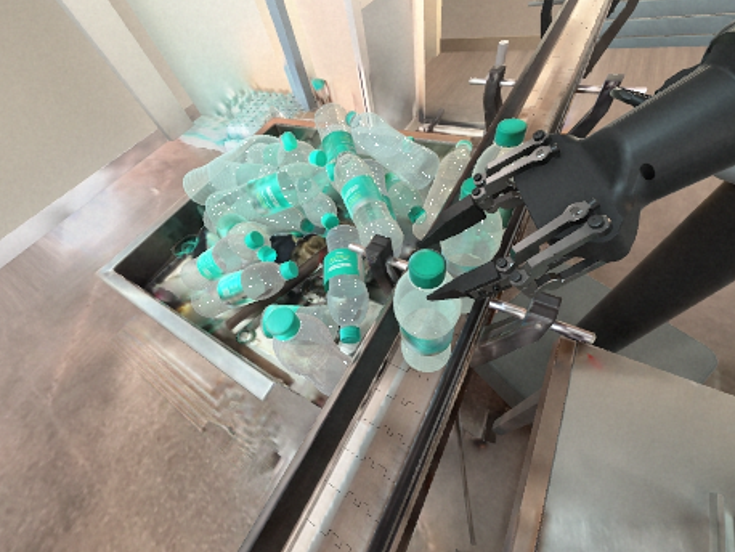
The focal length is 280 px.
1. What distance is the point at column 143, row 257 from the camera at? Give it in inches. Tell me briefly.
I'd estimate 24.1in.
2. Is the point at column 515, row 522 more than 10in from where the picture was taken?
yes
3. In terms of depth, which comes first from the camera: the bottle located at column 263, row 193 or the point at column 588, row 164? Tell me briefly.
I'd say the point at column 588, row 164.
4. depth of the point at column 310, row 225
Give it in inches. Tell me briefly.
That's 23.7in.
